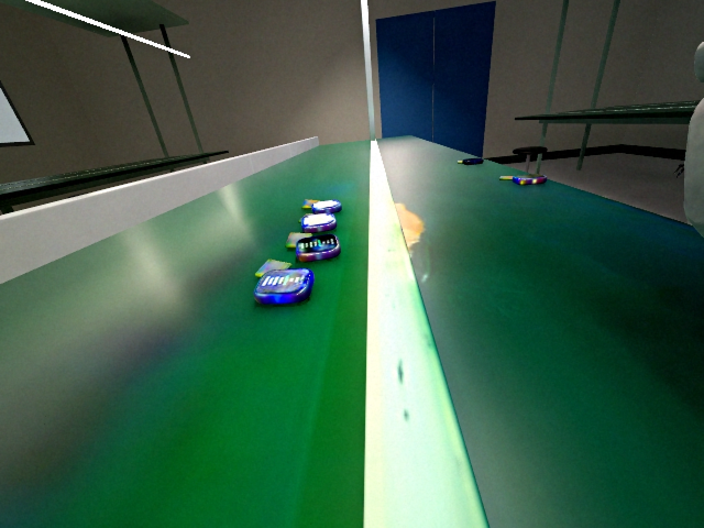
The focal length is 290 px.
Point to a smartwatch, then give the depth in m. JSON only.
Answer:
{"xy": [327, 223], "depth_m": 0.401}

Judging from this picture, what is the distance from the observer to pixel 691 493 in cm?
10.3

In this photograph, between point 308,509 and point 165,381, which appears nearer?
point 308,509

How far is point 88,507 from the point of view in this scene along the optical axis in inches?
4.74

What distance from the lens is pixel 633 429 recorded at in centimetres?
12.5

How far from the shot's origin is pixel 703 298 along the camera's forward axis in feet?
0.645

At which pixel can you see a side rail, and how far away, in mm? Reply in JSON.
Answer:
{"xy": [414, 406], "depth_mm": 142}

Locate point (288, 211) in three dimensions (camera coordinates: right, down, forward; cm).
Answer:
(-11.8, -9.8, 53.4)

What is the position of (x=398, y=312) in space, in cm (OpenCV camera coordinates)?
(3.5, 3.6, 21.2)

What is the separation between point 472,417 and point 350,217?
14.17 inches

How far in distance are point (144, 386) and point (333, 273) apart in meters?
0.171

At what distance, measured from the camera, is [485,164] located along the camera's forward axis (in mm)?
766

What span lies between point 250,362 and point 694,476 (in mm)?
212

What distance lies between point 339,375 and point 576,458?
114 millimetres

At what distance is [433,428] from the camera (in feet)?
0.430

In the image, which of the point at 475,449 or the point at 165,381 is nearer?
the point at 475,449

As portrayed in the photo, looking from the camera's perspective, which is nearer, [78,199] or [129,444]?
[129,444]

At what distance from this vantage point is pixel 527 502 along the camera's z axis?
10.6 centimetres

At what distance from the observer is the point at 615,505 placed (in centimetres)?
10.3
